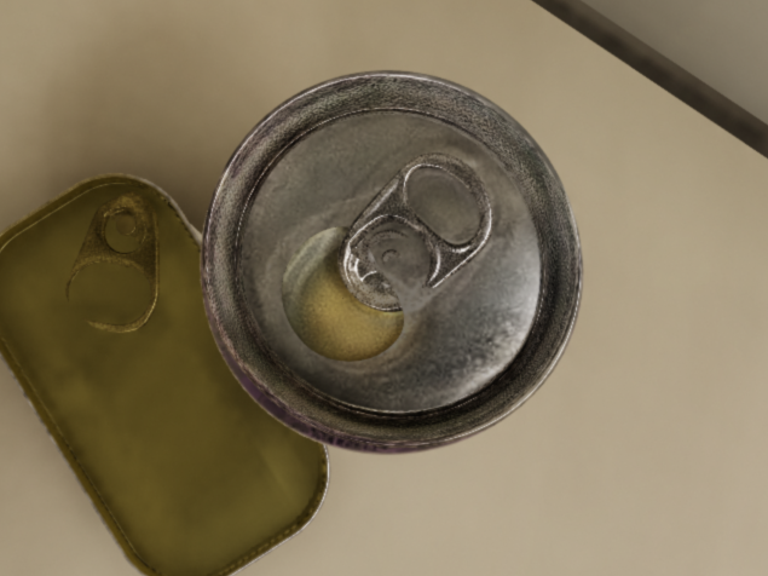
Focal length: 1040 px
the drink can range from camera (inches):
5.9
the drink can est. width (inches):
2.1
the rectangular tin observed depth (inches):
10.0
